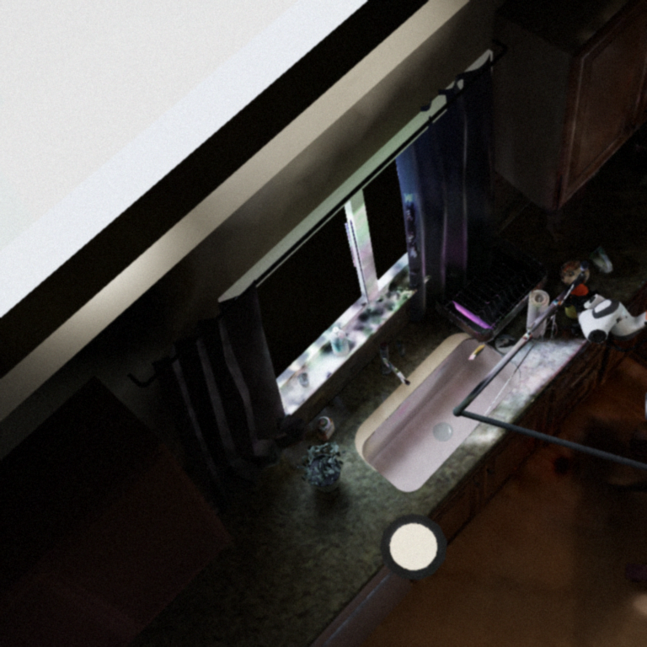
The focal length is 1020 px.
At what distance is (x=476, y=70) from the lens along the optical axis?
132.42 inches

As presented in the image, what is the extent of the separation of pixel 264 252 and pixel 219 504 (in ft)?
4.01

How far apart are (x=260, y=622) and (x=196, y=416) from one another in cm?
95.5

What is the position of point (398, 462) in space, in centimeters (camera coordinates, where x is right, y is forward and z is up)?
(31.9, 431.1, -58.6)

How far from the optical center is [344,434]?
416.9cm

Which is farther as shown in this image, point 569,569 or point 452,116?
point 569,569

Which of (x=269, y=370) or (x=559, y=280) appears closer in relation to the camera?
(x=269, y=370)

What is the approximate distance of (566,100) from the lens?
3387mm

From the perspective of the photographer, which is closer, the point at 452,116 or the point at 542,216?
the point at 452,116

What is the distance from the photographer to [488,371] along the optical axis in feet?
14.57

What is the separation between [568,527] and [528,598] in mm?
387

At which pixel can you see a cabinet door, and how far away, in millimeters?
(604, 99), 3593 millimeters

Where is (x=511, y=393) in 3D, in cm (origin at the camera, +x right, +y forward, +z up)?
(76.7, 415.8, -28.7)

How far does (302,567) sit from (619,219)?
2.04 m

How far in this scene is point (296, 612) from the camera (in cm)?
385.4

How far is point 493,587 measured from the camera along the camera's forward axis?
4706 millimetres

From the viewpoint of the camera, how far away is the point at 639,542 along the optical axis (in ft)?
15.47

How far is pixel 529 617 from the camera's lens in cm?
462.2

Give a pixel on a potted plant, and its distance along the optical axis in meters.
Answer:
(322, 474), 3.907 meters
